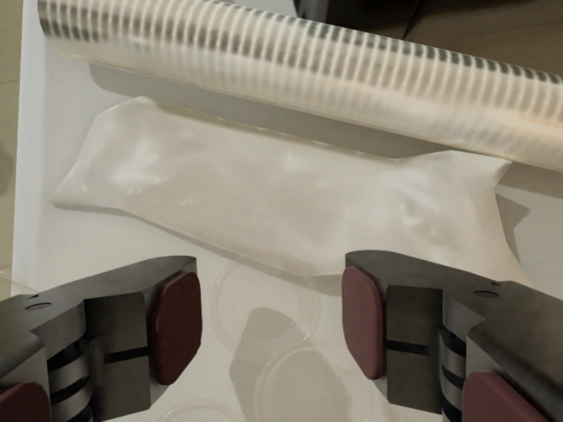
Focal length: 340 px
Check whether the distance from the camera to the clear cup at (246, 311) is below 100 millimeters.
No.
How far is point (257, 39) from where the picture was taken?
The depth is 159 millimeters.
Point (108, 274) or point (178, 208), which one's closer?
Going with point (108, 274).
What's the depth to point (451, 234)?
It's roughly 149 millimeters from the lens.
